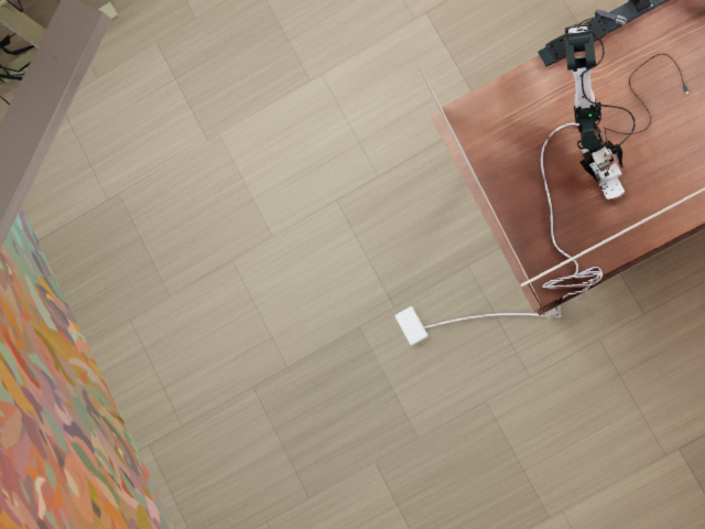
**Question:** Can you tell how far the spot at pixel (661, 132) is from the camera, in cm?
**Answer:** 444 centimeters

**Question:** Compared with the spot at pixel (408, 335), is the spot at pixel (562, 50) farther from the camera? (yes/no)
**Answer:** no

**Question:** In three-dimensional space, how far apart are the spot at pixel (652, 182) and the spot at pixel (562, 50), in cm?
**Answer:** 56 centimeters

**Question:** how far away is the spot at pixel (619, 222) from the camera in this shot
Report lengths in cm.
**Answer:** 442 centimeters

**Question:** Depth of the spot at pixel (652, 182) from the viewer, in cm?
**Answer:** 442 centimeters

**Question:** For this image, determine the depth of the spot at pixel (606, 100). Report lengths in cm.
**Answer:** 449 centimeters

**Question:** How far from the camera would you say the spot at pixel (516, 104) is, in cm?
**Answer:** 455 centimeters

